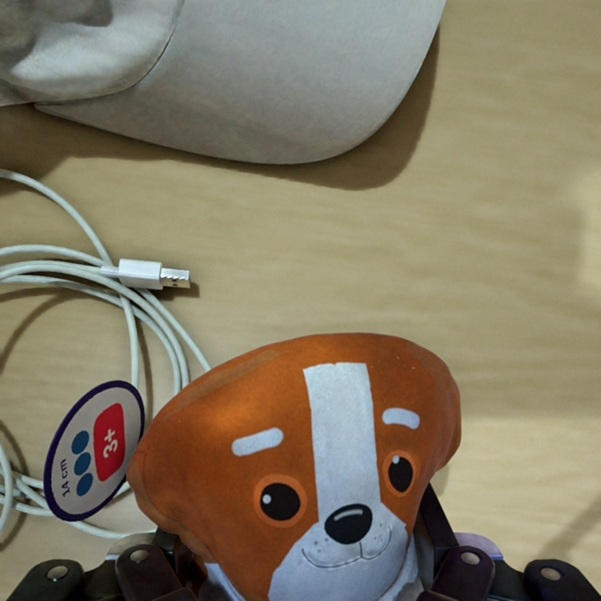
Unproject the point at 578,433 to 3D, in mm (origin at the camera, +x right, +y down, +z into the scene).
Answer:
(127, 61, 237)

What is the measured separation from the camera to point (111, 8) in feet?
0.518

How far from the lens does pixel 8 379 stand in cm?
22.6

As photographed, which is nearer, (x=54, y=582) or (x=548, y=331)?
(x=54, y=582)

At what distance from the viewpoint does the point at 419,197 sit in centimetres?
21.7

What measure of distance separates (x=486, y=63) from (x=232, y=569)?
0.203 meters

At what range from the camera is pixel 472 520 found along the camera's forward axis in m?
0.243

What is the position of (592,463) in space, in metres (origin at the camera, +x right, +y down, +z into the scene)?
(0.135, 0.075, 0.239)

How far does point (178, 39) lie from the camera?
0.159 m

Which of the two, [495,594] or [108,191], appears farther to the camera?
[108,191]

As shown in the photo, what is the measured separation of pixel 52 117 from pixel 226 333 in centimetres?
11.2

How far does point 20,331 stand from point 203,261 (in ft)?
0.277

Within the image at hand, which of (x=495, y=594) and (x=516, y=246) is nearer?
(x=495, y=594)

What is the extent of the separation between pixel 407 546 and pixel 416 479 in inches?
0.91

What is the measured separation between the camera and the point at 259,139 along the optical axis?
19.3cm

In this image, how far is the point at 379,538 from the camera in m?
0.142

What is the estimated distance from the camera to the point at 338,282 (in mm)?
222
